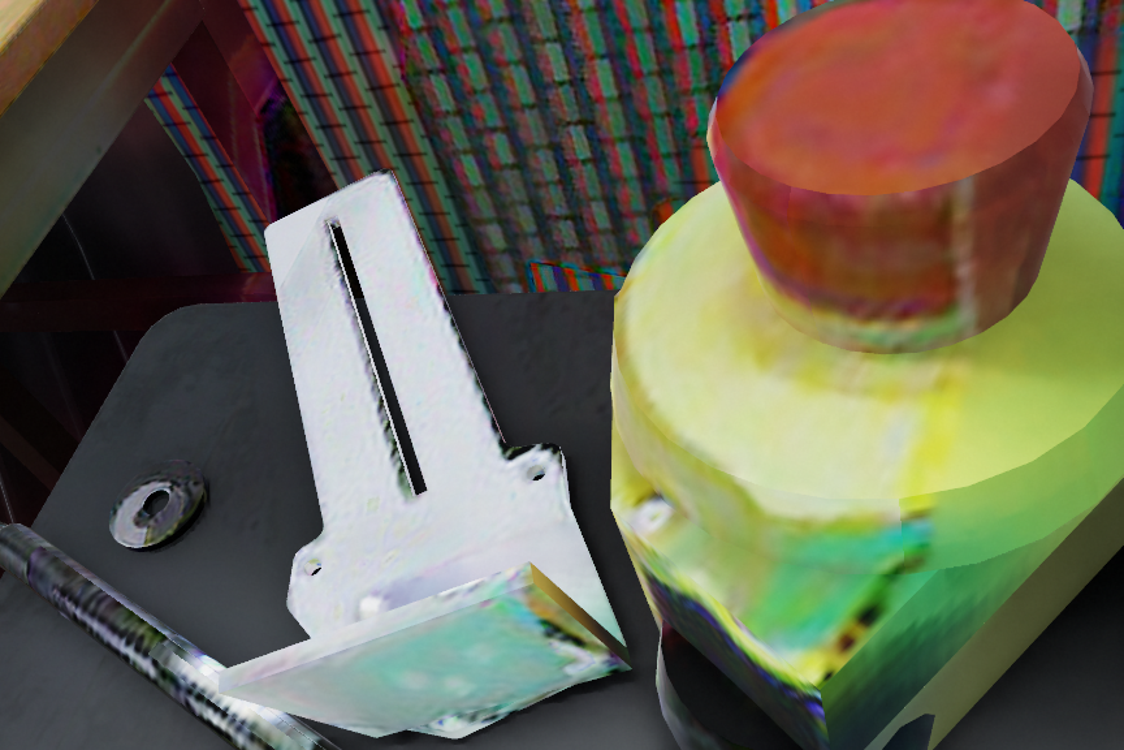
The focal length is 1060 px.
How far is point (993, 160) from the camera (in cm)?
10.6
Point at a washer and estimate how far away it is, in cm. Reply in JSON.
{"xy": [155, 526], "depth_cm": 24.4}
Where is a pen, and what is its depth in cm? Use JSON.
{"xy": [158, 643], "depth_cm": 20.9}
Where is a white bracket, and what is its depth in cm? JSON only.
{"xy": [488, 589], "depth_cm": 16.2}
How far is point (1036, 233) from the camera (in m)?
0.116
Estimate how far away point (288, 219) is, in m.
0.304
